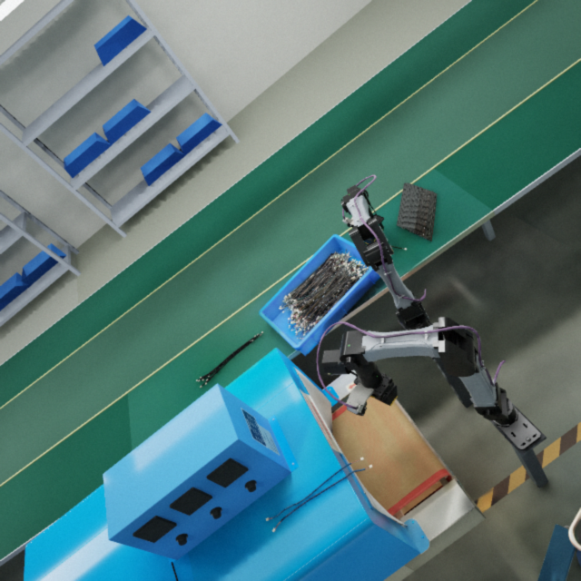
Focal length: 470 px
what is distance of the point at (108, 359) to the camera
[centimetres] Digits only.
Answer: 234
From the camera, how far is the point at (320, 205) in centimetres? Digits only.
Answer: 217
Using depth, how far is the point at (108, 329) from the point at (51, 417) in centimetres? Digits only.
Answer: 50
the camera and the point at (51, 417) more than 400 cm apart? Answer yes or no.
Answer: no
